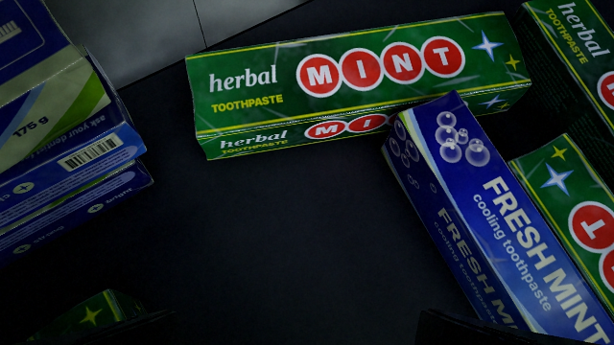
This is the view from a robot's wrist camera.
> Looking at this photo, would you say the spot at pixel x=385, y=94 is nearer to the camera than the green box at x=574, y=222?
no
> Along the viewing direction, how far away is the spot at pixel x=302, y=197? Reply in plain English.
It's roughly 10.9 in from the lens.
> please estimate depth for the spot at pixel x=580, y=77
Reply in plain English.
It's about 10.0 in away.
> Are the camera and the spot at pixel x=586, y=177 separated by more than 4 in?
yes
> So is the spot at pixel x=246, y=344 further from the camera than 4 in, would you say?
yes
